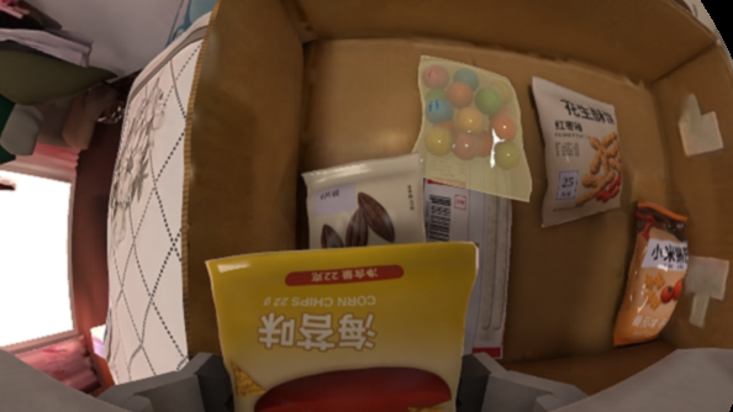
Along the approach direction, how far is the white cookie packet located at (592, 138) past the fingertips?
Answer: 5.2 centimetres.
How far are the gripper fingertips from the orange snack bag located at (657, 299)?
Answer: 23.7 centimetres.
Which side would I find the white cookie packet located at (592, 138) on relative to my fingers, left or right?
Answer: Right.
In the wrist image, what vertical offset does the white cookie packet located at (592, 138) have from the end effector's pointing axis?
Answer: Up 10.7 centimetres.
